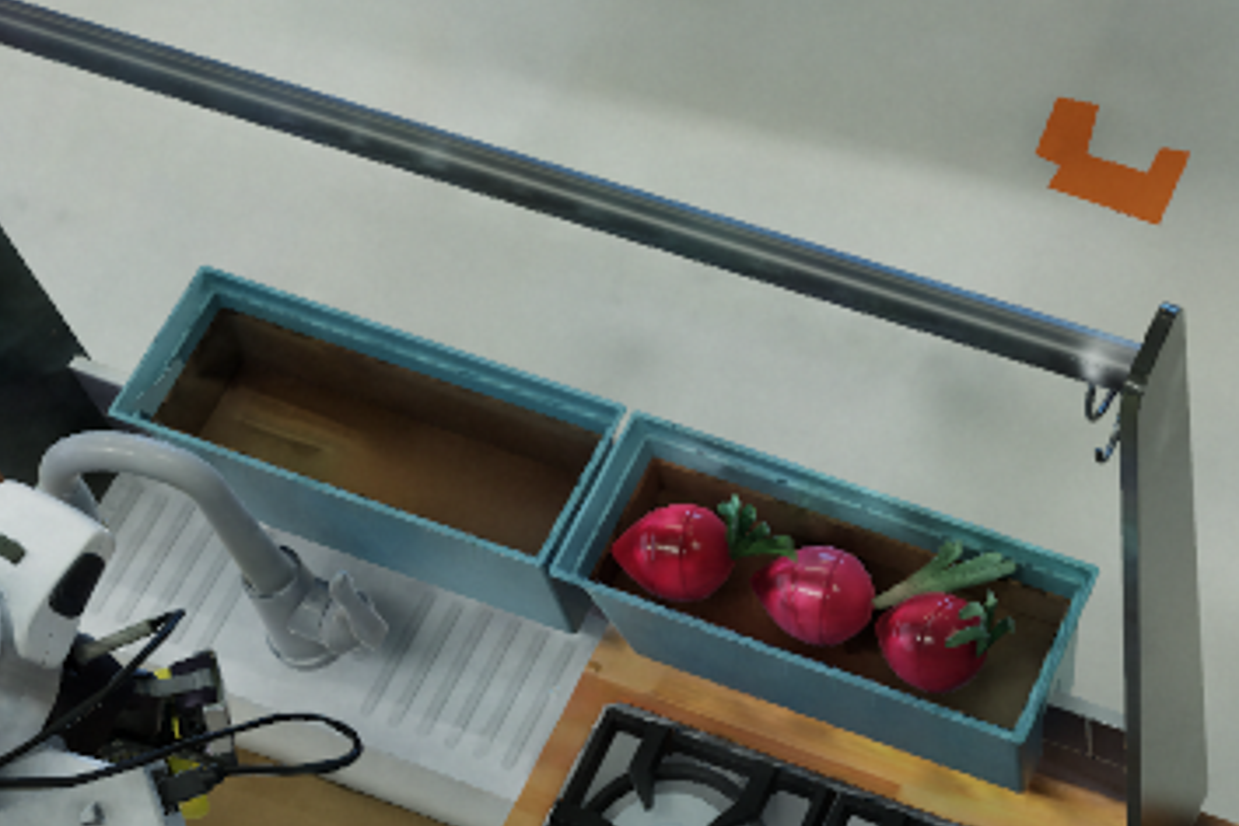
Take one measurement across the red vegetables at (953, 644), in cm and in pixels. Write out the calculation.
Real size ~ 5.1 cm
Endpoints: (911, 595), (976, 672)
Apparent size = sqrt((976 - 911)**2 + (672 - 595)**2) = 101 px
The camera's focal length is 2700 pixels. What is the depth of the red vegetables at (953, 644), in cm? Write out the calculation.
Distance from the camera = focal length * real size / apparent size = 2700 * 5.1 / 101 = 136.3 cm
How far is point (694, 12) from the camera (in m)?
2.471
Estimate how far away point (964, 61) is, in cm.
241.9
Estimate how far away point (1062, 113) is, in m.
2.382
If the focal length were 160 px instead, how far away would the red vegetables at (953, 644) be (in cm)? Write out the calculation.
Distance from the camera = focal length * real size / apparent size = 160 * 5.1 / 101 = 8.1 cm
